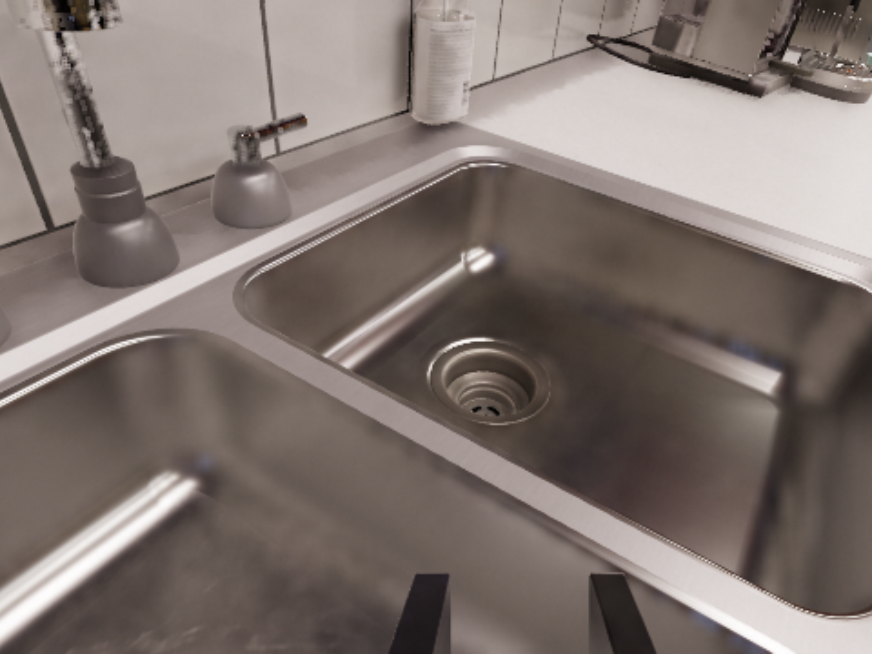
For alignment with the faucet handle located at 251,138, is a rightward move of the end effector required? nope
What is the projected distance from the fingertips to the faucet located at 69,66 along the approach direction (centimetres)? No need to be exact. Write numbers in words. nineteen centimetres
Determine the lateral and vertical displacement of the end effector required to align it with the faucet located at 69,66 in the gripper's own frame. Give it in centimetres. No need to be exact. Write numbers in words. twenty-three centimetres to the left / eighteen centimetres up
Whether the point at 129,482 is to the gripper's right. nope
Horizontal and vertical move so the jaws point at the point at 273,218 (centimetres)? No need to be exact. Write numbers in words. eighteen centimetres to the left / thirteen centimetres up
